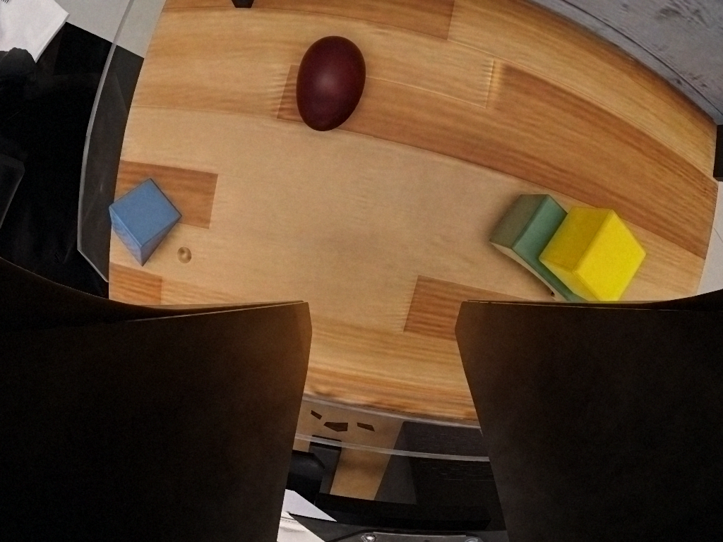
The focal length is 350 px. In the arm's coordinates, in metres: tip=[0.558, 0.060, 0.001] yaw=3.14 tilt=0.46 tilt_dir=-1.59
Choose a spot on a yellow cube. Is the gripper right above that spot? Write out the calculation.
Yellow cube: pixel (601, 238)
Where the gripper would land: (373, 262)
Error right in the image ≈ 0.082 m
Error up in the image ≈ 0.020 m
Image right, in the arm's axes = (cos(yaw), sin(yaw)) = (cos(3.14), sin(3.14)) = (-1.000, 0.002)
Image up, in the arm's axes = (-sin(yaw), cos(yaw)) = (-0.002, -1.000)
Move = error right * image right + error up * image up = 0.082 * (-1.000, 0.002) + 0.020 * (-0.002, -1.000) = (-0.082, -0.020) m
New position = tip + move = (0.558, 0.060) + (-0.082, -0.020) = (0.476, 0.040) m
Distance to move = sqrt((-0.082)^2 + (-0.020)^2) = 0.084 m
Lined up (within 0.02 m)? 0.084 >= 0.02, so no
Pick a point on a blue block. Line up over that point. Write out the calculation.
Blue block: pixel (147, 218)
Where the gripper would land: (373, 262)
Error right in the image ≈ -0.113 m
Error up in the image ≈ 0.025 m
Image right, in the arm's axes = (cos(yaw), sin(yaw)) = (cos(3.14), sin(3.14)) = (-1.000, 0.002)
Image up, in the arm's axes = (-sin(yaw), cos(yaw)) = (-0.002, -1.000)
Move = error right * image right + error up * image up = -0.113 * (-1.000, 0.002) + 0.025 * (-0.002, -1.000) = (0.113, -0.025) m
New position = tip + move = (0.558, 0.060) + (0.113, -0.025) = (0.671, 0.035) m
Distance to move = sqrt(0.113^2 + (-0.025)^2) = 0.116 m
Lined up to begin with (within 0.02 m)? 0.116 >= 0.02, so no
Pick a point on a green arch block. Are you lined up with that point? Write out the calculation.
Green arch block: pixel (516, 240)
Where the gripper would land: (373, 262)
Error right in the image ≈ 0.059 m
Error up in the image ≈ 0.015 m
Image right, in the arm's axes = (cos(yaw), sin(yaw)) = (cos(3.14), sin(3.14)) = (-1.000, 0.002)
Image up, in the arm's axes = (-sin(yaw), cos(yaw)) = (-0.002, -1.000)
Move = error right * image right + error up * image up = 0.059 * (-1.000, 0.002) + 0.015 * (-0.002, -1.000) = (-0.059, -0.015) m
New position = tip + move = (0.558, 0.060) + (-0.059, -0.015) = (0.499, 0.045) m
Distance to move = sqrt((-0.059)^2 + (-0.015)^2) = 0.061 m
Lined up (within 0.02 m)? 0.061 >= 0.02, so no
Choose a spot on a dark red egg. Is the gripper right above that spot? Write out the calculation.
Dark red egg: pixel (323, 89)
Where the gripper would land: (373, 262)
Error right in the image ≈ -0.022 m
Error up in the image ≈ 0.079 m
Image right, in the arm's axes = (cos(yaw), sin(yaw)) = (cos(3.14), sin(3.14)) = (-1.000, 0.002)
Image up, in the arm's axes = (-sin(yaw), cos(yaw)) = (-0.002, -1.000)
Move = error right * image right + error up * image up = -0.022 * (-1.000, 0.002) + 0.079 * (-0.002, -1.000) = (0.022, -0.079) m
New position = tip + move = (0.558, 0.060) + (0.022, -0.079) = (0.580, -0.019) m
Distance to move = sqrt(0.022^2 + (-0.079)^2) = 0.082 m
Lined up (within 0.02 m)? 0.082 >= 0.02, so no
